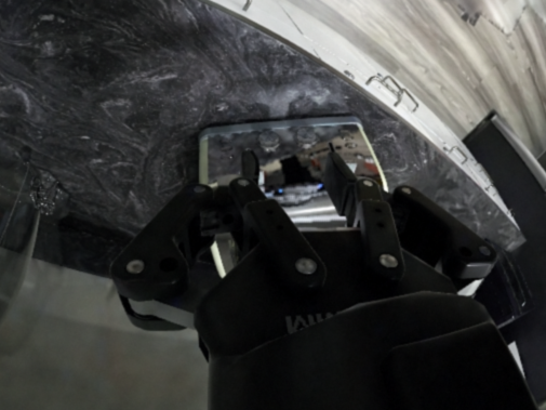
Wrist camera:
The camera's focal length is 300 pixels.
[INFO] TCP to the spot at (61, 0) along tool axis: 21.8 cm.
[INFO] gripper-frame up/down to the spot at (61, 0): Up by 14.7 cm.
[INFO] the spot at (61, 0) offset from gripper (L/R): Left by 26.2 cm.
